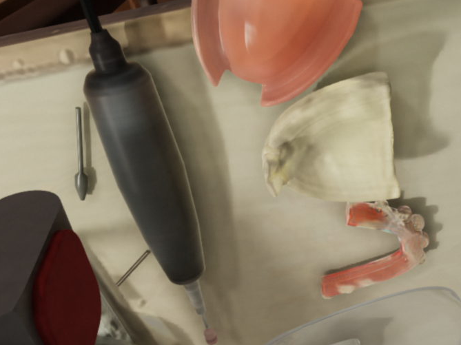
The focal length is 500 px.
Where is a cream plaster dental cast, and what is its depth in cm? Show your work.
Location: (339, 120)
Opposite edges: (264, 146), (393, 134)
Size in pixels = sqrt((393 - 264)**2 + (146 - 134)**2) = 130 px
True size ~ 5.4 cm
Depth = focal length * true size / size in pixels = 500 * 5.4 / 130 = 20.8 cm
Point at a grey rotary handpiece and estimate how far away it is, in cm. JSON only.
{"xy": [140, 119], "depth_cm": 19.6}
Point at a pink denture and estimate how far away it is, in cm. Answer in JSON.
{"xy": [330, 284], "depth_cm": 27.7}
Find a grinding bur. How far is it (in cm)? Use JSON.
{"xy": [82, 184], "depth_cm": 23.7}
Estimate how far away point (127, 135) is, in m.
0.197
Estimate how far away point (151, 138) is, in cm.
20.2
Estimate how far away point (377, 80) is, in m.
0.189
